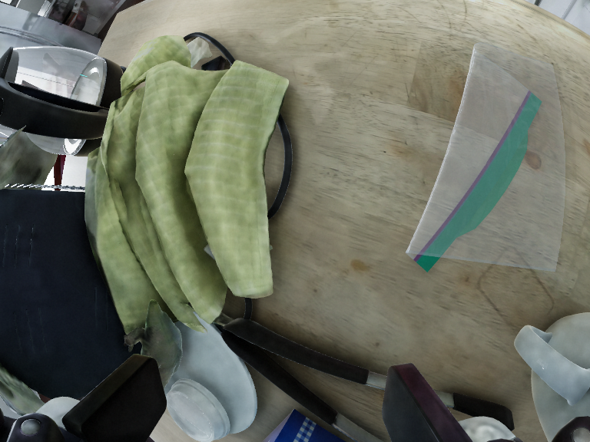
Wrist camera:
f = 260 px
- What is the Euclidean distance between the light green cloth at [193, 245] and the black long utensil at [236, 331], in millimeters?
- around 80 millimeters
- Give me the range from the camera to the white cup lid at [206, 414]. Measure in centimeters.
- around 21.1 centimeters
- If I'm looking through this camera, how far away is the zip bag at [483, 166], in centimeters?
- around 14.6 centimeters
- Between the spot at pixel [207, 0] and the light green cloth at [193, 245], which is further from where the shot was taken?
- the spot at pixel [207, 0]
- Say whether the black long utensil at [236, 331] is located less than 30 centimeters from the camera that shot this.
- yes
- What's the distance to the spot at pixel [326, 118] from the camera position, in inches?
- around 7.6 inches
